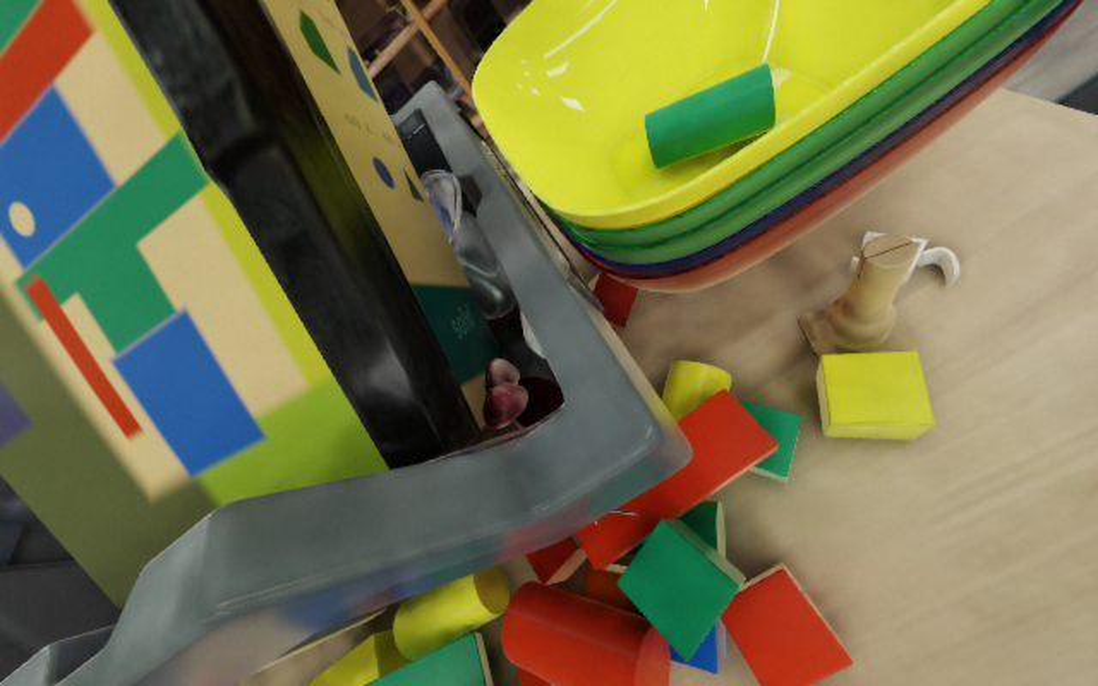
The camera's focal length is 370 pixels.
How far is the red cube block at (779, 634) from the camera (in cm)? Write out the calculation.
Real size ≈ 3.1 cm
Edge pixels: (743, 656), (819, 611)
Apparent size = √((819 - 743)² + (656 - 611)²) = 88 px
Distance = focal length × real size / apparent size = 370 × 3.1 / 88 = 13.0 cm
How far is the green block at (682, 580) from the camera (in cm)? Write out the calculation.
Real size ≈ 3.5 cm
Edge pixels: (648, 620), (711, 547)
Apparent size = √((711 - 648)² + (620 - 547)²) = 96 px
Distance = focal length × real size / apparent size = 370 × 3.5 / 96 = 13.5 cm
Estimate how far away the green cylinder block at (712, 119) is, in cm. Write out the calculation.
Real size ≈ 3.0 cm
Edge pixels: (701, 89), (723, 147)
Apparent size = √((723 - 701)² + (147 - 89)²) = 62 px
Distance = focal length × real size / apparent size = 370 × 3.0 / 62 = 17.9 cm
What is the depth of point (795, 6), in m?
0.20
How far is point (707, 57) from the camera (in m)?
0.23
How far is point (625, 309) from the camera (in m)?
0.24
